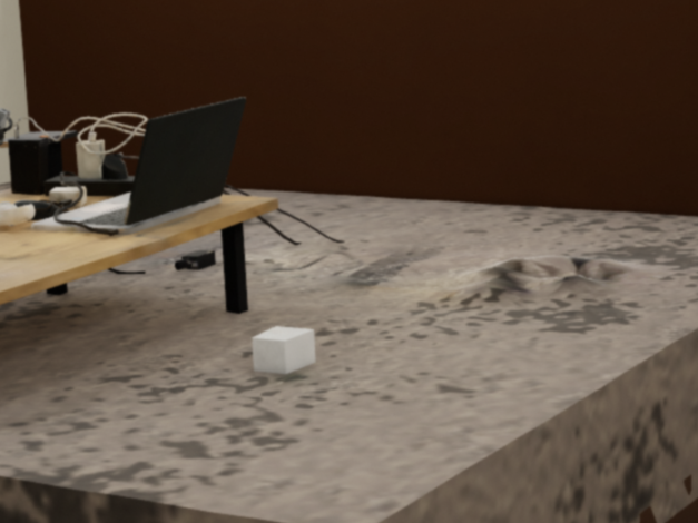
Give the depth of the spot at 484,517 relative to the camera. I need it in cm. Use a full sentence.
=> The distance from the camera to the spot at 484,517 is 282 centimeters.
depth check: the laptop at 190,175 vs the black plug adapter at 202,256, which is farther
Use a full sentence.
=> From the camera's viewpoint, the farther of the laptop at 190,175 and the black plug adapter at 202,256 is the black plug adapter.
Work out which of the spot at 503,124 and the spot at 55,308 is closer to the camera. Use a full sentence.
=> Weighing the spot at 503,124 against the spot at 55,308 for camera distance, the nearer is the spot at 55,308.
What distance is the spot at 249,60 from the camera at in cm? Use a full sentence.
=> The spot at 249,60 lies at roughly 495 centimeters from the camera.
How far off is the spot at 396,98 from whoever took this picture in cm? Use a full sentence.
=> The distance from the camera to the spot at 396,98 comes out to 475 centimeters.
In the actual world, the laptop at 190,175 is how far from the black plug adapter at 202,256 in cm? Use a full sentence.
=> The actual distance between the laptop at 190,175 and the black plug adapter at 202,256 is close to 59 centimeters.
